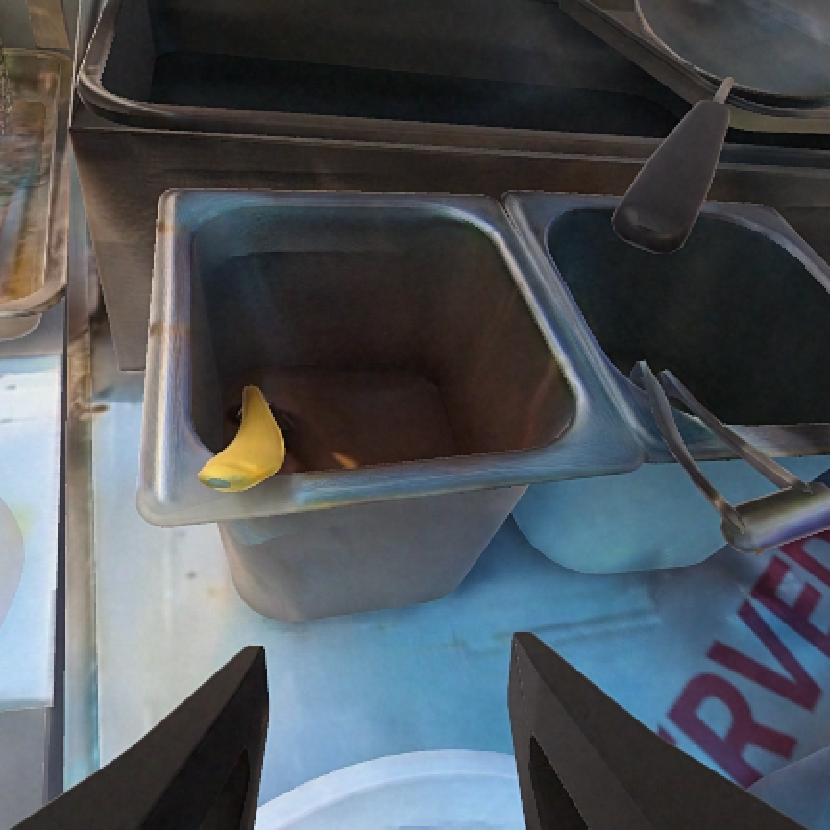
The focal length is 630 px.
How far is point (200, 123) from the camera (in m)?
0.295
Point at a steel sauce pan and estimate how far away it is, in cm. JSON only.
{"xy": [433, 421], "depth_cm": 34.6}
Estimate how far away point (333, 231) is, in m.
0.301
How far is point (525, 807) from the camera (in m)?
0.088
